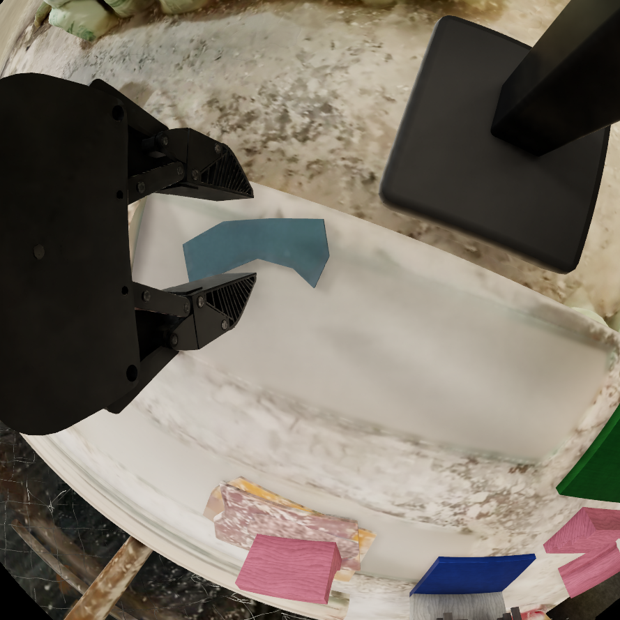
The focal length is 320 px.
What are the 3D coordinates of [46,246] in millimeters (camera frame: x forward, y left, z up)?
(49, 55, 11)

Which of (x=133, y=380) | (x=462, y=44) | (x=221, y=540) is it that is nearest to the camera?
(x=133, y=380)

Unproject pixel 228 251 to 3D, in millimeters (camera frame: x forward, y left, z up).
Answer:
(218, 59, 41)

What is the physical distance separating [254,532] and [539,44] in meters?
0.854

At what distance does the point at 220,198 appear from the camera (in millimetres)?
173

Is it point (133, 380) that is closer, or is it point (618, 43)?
point (133, 380)

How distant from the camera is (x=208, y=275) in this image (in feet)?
0.744

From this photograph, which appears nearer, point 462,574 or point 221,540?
point 462,574

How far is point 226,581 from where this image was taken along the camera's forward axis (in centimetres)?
33.2

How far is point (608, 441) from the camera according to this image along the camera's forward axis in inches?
6.75

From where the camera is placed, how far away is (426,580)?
0.864 ft

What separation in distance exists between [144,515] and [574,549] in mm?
572

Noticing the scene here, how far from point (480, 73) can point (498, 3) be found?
1.971ft

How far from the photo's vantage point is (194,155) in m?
0.118

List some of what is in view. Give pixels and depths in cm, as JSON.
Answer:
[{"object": "flat blue curved plate", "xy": [311, 242], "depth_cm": 20.1}, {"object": "mottled maroon slab", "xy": [254, 509], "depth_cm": 28.1}, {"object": "pink stepped block", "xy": [588, 529], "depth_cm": 17.7}, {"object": "white molding", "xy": [150, 535], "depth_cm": 35.0}, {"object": "ovolo moulding length", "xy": [586, 561], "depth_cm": 20.7}]

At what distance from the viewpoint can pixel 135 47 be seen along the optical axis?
99.5cm

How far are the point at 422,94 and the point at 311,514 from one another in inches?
32.38

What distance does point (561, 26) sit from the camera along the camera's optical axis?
214 mm
